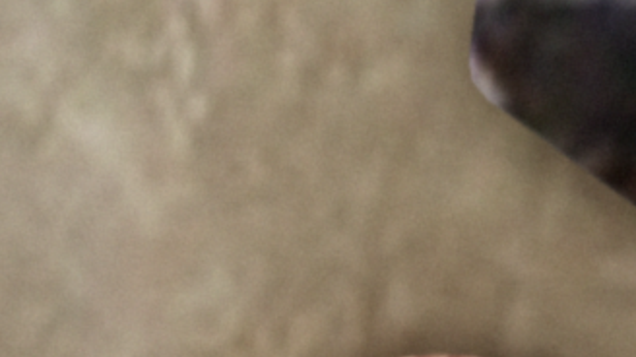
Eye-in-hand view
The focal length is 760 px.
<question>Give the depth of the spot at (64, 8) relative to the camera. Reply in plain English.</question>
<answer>The spot at (64, 8) sits 10.6 cm from the camera.</answer>
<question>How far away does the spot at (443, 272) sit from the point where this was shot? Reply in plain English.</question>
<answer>Along the camera's viewing axis, the spot at (443, 272) is 9.4 cm out.</answer>
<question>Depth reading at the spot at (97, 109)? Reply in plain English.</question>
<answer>Along the camera's viewing axis, the spot at (97, 109) is 10.4 cm out.</answer>
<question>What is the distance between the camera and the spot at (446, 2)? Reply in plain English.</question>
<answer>The distance from the camera to the spot at (446, 2) is 9.6 cm.</answer>
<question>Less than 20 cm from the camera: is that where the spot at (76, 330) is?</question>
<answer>yep</answer>
